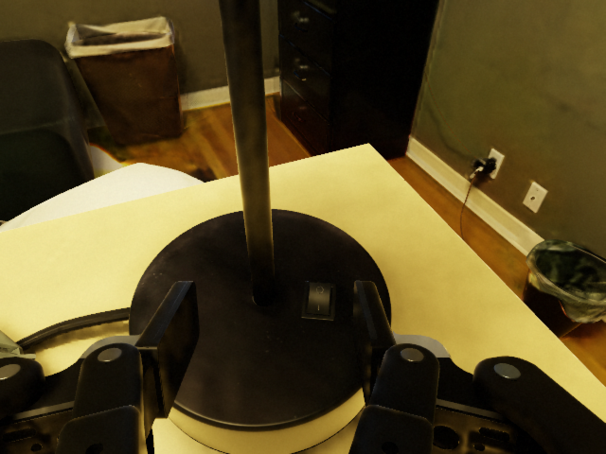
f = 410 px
distance from camera to the lamp cord at (102, 319) (cm)?
Answer:
about 19.9 centimeters
Answer this for the image: pixel (527, 228) closer to the camera than pixel (337, 192)? Answer yes or no.
Answer:
no
How far does the camera sit from pixel (331, 395) (cm)?
Answer:
about 15.5 centimeters
